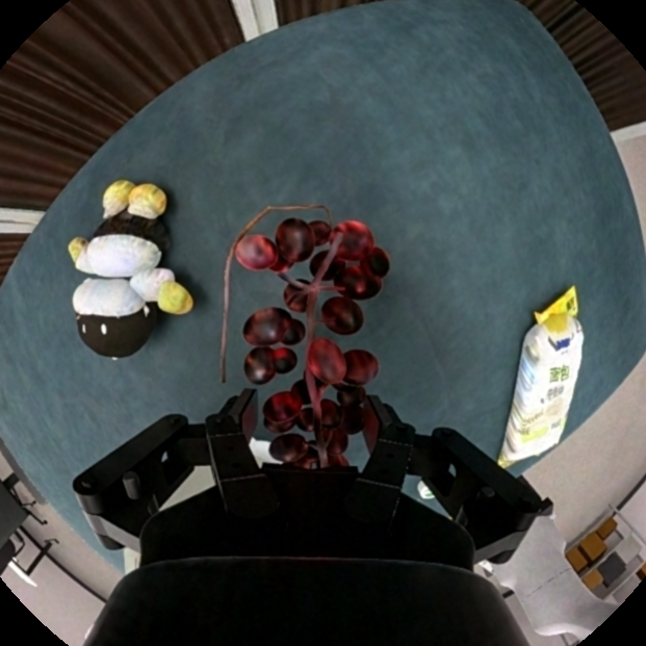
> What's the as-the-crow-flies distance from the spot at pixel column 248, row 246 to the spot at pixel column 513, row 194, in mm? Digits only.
295
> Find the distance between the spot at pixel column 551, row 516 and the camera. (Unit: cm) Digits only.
33.6
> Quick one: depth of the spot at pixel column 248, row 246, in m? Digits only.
0.115
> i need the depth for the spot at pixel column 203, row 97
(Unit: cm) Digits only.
21.4
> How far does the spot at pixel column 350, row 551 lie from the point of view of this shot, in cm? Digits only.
4.8
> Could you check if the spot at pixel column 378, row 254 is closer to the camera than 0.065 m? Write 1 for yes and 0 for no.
0
